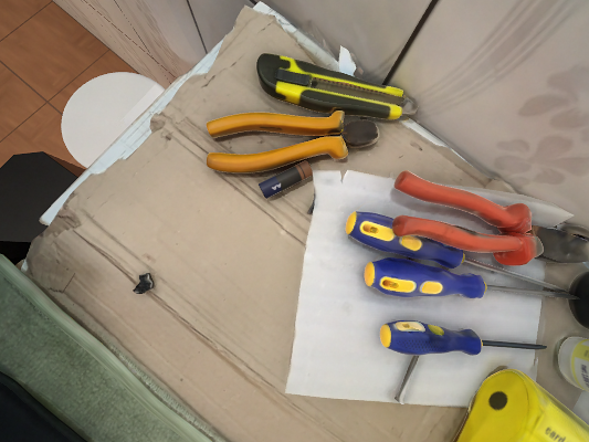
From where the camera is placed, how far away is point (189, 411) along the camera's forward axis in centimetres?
22.7

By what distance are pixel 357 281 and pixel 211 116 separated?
212 millimetres

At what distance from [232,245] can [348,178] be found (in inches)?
5.02

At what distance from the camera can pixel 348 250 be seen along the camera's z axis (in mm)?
231

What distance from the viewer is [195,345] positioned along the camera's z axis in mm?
220

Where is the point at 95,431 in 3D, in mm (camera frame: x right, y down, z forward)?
(-173, 184, 224)

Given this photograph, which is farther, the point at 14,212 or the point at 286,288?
the point at 14,212

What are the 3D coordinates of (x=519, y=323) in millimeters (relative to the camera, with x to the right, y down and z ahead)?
(220, 100, 229)

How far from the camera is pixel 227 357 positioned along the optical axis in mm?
218

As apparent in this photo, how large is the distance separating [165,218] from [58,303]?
12.7 centimetres

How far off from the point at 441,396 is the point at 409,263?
12.7cm

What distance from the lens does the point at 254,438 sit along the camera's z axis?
22.1cm

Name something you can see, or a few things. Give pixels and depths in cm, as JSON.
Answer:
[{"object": "utility knife", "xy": [301, 81], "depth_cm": 23.2}, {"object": "orange pliers", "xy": [509, 220], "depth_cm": 21.3}, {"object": "yellow cutting pliers", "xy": [264, 123], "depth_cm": 22.8}, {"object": "blue screwdriver", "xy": [392, 269], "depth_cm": 20.2}]

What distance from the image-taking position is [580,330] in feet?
0.77

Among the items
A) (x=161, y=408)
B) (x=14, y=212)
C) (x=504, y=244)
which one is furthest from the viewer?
(x=14, y=212)

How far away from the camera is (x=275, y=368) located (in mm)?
217

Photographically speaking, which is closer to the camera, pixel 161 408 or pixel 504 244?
pixel 504 244

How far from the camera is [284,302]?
0.736 feet
